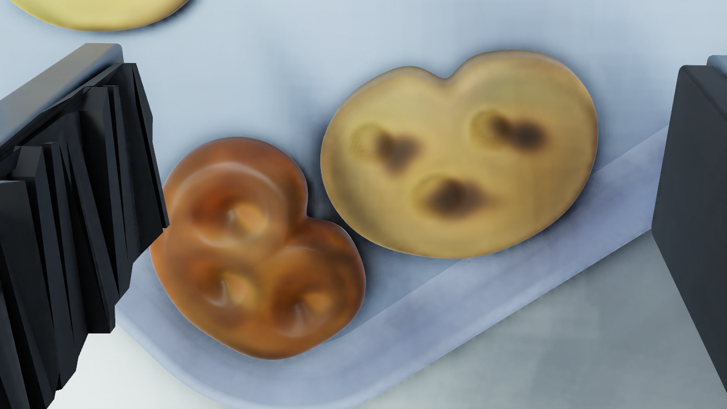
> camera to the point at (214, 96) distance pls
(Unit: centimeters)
approximately 15.6 centimeters
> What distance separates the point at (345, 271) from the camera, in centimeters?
approximately 16.1 centimeters
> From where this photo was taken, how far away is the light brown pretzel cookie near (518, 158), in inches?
approximately 5.8 inches
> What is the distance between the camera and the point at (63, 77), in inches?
approximately 3.0 inches
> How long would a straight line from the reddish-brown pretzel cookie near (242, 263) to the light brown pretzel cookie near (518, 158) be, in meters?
approximately 0.055 meters
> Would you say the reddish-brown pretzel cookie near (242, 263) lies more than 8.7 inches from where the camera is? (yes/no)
no
